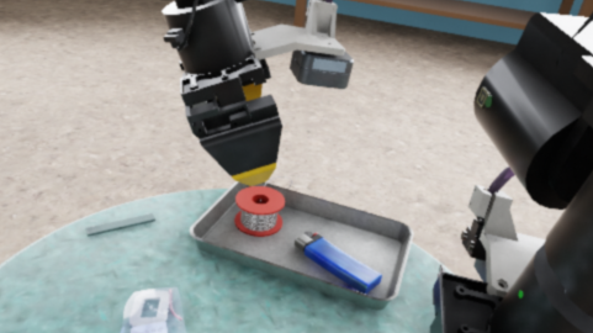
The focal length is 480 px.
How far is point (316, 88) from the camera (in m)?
2.172
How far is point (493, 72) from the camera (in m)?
0.232
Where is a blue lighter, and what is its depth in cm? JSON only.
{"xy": [356, 276], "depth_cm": 38.8}
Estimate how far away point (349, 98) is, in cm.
210.7
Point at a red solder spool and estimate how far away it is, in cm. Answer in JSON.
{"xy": [265, 223], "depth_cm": 43.9}
